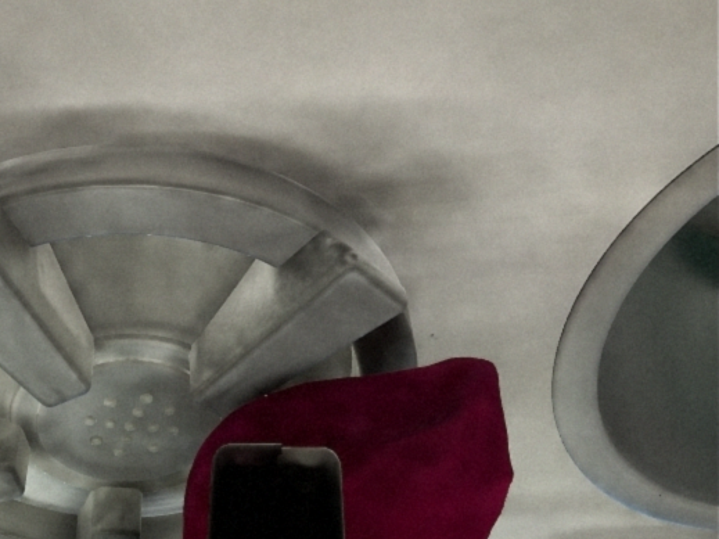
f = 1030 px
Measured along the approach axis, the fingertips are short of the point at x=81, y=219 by 3 in.
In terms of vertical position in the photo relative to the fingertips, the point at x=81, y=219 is further up.
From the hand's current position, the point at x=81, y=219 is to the left.
